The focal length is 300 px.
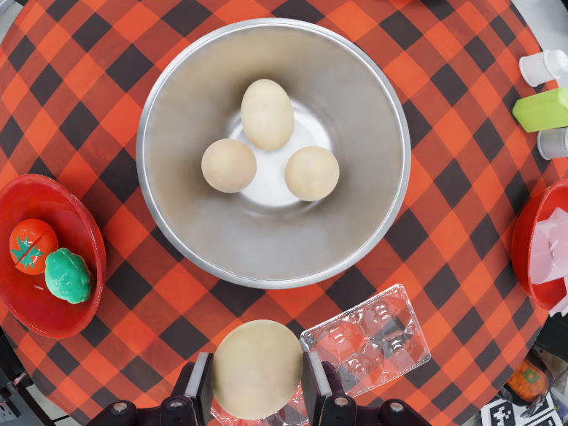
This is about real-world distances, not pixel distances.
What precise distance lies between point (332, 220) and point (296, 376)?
15.3cm

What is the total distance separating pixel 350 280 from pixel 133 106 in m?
0.28

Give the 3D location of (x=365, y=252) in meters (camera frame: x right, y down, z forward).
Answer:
(0.059, 0.028, 0.208)

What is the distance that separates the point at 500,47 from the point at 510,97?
2.77 inches

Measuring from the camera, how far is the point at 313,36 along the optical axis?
195mm

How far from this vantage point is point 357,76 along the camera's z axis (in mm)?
210

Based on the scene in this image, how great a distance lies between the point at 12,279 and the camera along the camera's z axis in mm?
223

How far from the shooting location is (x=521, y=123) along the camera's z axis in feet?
0.94

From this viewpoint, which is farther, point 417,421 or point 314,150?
point 314,150

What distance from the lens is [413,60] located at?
27.4 cm

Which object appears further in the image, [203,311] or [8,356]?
[8,356]

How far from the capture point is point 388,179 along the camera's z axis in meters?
0.22

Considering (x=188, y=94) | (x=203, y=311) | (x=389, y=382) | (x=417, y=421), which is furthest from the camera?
(x=389, y=382)

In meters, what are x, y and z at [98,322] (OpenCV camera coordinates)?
(-0.204, 0.121, 0.269)

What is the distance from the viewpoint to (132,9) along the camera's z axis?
0.797 ft

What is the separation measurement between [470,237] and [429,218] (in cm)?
6.5

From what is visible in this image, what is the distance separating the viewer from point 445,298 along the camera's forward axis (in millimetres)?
301
